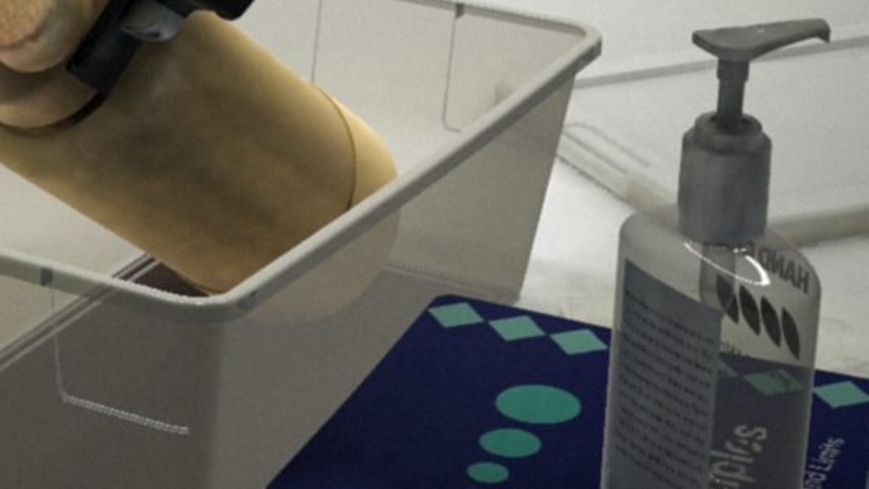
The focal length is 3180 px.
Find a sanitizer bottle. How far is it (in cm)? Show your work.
Position in the image: (746, 292)
Endpoints: (617, 247), (809, 260)
Span in the image = sqrt((809 - 617)^2 + (260 - 247)^2) = 192 px
Physical span ≈ 6.1 cm
Depth = focal length * physical span / span in the image = 3180 * 6.1 / 192 = 101.0 cm
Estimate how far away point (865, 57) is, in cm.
156.3
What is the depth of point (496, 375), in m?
1.140
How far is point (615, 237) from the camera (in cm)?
137.1
